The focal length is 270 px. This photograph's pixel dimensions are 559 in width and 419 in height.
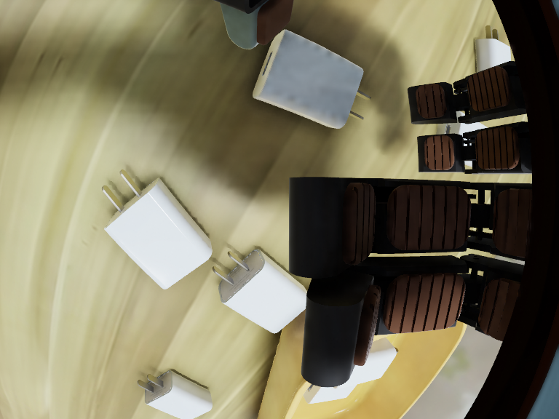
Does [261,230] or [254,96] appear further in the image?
[261,230]

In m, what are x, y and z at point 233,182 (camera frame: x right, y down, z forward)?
(-0.025, -0.015, 0.147)

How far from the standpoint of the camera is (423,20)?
144 mm

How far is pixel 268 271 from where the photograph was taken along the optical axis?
147 millimetres

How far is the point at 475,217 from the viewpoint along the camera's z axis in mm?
70

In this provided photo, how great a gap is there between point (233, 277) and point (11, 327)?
195 millimetres

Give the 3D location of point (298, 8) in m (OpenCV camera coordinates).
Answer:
(0.010, -0.111, 0.122)

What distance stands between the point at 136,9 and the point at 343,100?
117 mm

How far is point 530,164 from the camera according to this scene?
0.076 meters

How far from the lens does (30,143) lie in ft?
0.335

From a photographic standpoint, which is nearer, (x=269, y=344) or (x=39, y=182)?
(x=39, y=182)

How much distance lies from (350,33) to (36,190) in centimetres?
20.4

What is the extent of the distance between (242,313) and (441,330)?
7.23 inches

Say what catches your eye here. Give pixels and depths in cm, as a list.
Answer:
- white plug [294, 58]: 11.1 cm

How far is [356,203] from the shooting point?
0.052m

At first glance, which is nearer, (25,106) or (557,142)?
(557,142)

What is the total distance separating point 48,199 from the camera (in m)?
0.116

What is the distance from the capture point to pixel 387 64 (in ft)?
0.488
